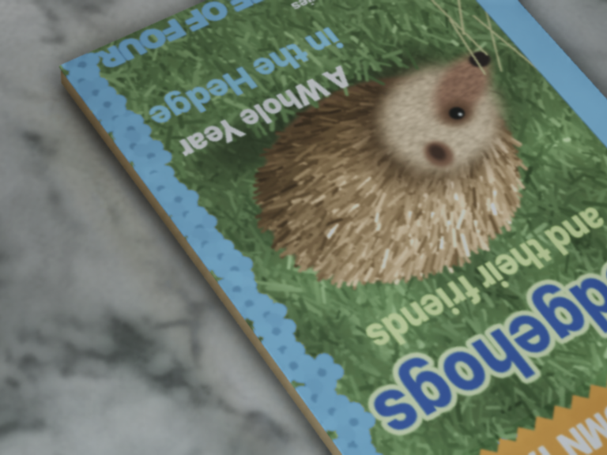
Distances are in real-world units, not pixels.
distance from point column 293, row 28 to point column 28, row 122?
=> 3.2 inches
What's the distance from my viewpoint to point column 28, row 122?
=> 21.3 inches
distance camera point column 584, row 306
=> 20.2 inches
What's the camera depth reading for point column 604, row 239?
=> 20.7 inches
